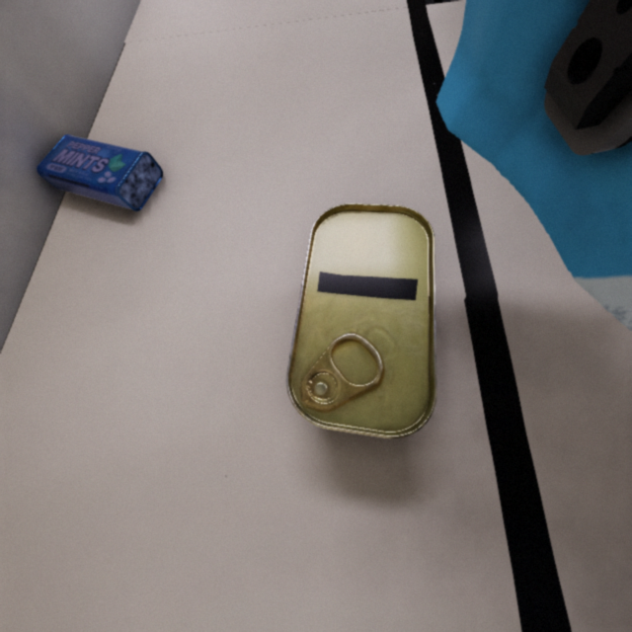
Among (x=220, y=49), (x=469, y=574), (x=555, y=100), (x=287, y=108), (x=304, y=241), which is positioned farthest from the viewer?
(x=220, y=49)

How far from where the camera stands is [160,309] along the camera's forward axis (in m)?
0.175

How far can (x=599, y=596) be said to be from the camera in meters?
0.110

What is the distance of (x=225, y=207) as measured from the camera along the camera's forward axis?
19.7 centimetres

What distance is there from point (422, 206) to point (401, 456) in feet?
0.510

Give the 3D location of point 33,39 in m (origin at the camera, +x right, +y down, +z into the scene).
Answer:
(-0.213, -0.208, 0.200)

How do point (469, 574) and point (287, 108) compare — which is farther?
point (287, 108)

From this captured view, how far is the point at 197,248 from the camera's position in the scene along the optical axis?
0.616 ft

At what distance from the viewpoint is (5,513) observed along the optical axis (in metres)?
0.143

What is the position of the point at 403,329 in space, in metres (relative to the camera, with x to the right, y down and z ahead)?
(0.035, 0.005, 0.107)

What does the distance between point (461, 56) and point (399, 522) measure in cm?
18.8

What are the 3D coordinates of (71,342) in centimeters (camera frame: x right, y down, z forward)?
(-15.9, 1.7, 17.3)

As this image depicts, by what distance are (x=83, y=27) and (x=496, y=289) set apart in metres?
0.409

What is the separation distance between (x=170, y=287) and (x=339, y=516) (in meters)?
0.168

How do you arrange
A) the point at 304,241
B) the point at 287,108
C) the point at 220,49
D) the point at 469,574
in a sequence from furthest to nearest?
1. the point at 220,49
2. the point at 287,108
3. the point at 304,241
4. the point at 469,574

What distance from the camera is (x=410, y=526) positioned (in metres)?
0.124

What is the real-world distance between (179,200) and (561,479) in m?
0.286

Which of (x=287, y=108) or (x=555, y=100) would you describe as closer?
(x=555, y=100)

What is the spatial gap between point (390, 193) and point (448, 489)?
0.181m

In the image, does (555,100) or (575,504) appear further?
(575,504)

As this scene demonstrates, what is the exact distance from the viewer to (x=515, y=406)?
13.6 cm

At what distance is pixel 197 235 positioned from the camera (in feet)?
0.628

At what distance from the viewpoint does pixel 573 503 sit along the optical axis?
121mm
